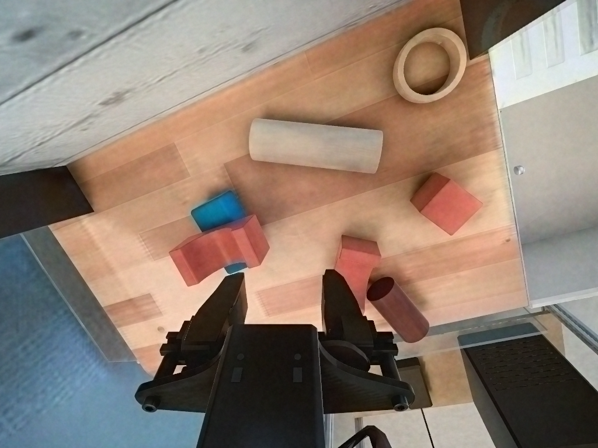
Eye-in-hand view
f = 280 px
The pale cylinder near 283,143 is at a depth of 7 inches.
The surface at 272,218 is at a depth of 9 inches.
The red arch block near 203,258 is at a depth of 8 inches.
